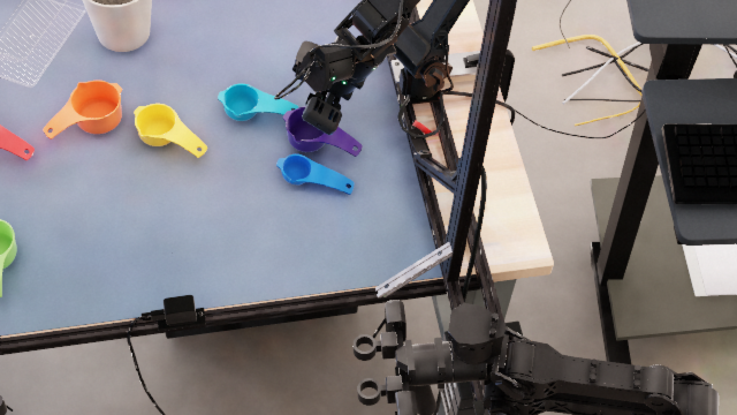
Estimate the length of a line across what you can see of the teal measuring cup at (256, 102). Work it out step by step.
True span ~ 11.9 cm
Edges: (221, 102), (289, 102)
Apparent span = 289 - 221 = 68 px
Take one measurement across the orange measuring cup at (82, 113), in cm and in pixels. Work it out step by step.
True span ~ 8.6 cm
Edges: (79, 82), (84, 131)
Apparent span = sqrt((84 - 79)**2 + (131 - 82)**2) = 49 px
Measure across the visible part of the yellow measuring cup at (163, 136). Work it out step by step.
True span ~ 6.4 cm
Edges: (153, 146), (181, 121)
Apparent span = sqrt((181 - 153)**2 + (146 - 121)**2) = 38 px
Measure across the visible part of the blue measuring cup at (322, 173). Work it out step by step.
True span ~ 12.6 cm
Edges: (276, 165), (349, 179)
Apparent span = sqrt((349 - 276)**2 + (179 - 165)**2) = 74 px
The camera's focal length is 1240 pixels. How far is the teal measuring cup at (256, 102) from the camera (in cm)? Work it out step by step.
Depth = focal length * true span / apparent span = 1240 * 11.9 / 68 = 217.0 cm
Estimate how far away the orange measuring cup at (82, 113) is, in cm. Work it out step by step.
Depth = focal length * true span / apparent span = 1240 * 8.6 / 49 = 217.6 cm
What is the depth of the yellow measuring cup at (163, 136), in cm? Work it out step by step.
Depth = focal length * true span / apparent span = 1240 * 6.4 / 38 = 208.8 cm
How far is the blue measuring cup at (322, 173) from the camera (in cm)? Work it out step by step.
Depth = focal length * true span / apparent span = 1240 * 12.6 / 74 = 211.1 cm
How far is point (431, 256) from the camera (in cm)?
192.6
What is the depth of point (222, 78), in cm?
221.0
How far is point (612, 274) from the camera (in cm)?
284.3
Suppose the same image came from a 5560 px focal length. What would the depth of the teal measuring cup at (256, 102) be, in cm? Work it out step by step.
Depth = focal length * true span / apparent span = 5560 * 11.9 / 68 = 973.0 cm
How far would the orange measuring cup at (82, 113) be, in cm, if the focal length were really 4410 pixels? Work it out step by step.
Depth = focal length * true span / apparent span = 4410 * 8.6 / 49 = 774.0 cm
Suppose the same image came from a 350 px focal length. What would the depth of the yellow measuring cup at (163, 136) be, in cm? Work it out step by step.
Depth = focal length * true span / apparent span = 350 * 6.4 / 38 = 58.9 cm
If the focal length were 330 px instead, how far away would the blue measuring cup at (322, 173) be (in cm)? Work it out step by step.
Depth = focal length * true span / apparent span = 330 * 12.6 / 74 = 56.2 cm
